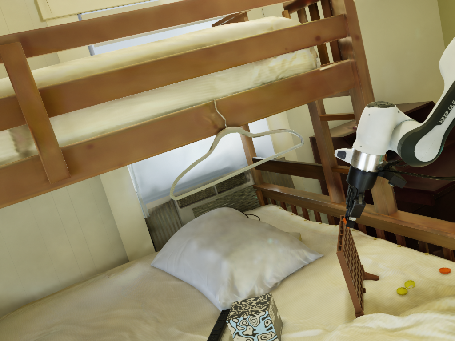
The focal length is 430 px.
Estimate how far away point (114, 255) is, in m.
2.290
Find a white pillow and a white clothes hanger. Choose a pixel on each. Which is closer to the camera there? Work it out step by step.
White pillow: at (217, 241), depth ≈ 166.3 cm
White clothes hanger: at (227, 130), depth ≈ 128.7 cm
Comparison: 128.7 < 166.3
Closer to the camera: white clothes hanger
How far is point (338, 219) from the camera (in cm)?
276.0
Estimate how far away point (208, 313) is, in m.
1.529
